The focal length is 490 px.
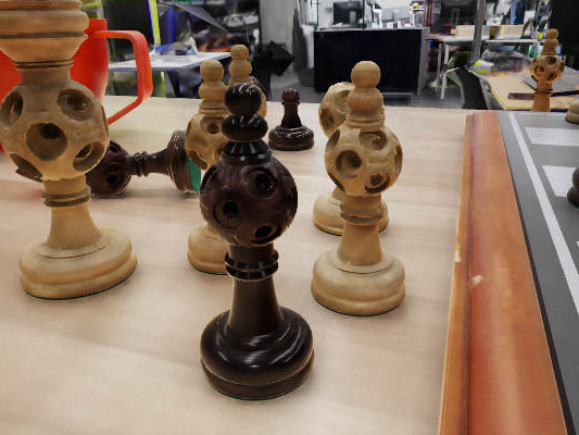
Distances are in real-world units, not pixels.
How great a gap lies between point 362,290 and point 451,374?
0.042 m

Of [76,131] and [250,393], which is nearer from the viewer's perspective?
[250,393]

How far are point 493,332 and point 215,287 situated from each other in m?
0.085

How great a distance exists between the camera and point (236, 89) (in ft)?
0.315

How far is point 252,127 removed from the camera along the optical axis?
0.097m

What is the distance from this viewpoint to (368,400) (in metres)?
0.111

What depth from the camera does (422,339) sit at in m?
0.131

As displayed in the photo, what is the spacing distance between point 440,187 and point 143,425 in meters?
0.185

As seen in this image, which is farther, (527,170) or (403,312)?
(527,170)

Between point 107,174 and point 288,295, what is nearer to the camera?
point 288,295

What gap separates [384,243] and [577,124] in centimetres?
17.0

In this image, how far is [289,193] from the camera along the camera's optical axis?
0.343 ft

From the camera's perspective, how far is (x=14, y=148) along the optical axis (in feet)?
0.446

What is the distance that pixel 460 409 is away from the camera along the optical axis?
0.090 m

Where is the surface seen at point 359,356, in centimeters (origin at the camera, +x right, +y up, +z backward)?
(1.8, -3.5, -12.5)

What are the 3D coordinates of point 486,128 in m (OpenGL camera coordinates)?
(0.112, 0.051, -0.283)

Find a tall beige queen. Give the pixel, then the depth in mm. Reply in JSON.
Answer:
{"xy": [29, 116], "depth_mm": 133}

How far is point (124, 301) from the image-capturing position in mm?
151
